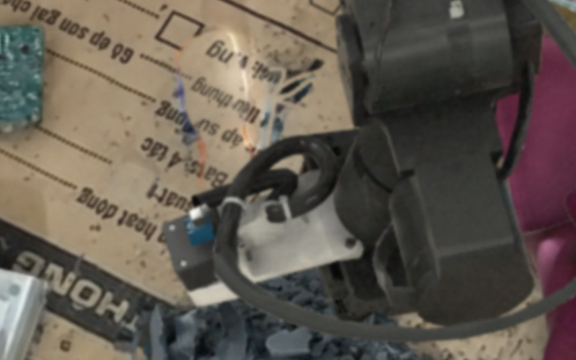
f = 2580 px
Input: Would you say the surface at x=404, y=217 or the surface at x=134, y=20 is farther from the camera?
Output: surface at x=134, y=20
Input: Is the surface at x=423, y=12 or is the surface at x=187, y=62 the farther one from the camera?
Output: surface at x=187, y=62
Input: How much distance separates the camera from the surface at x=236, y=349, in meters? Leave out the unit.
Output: 1.43
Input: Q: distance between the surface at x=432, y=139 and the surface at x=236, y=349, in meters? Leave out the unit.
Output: 0.29
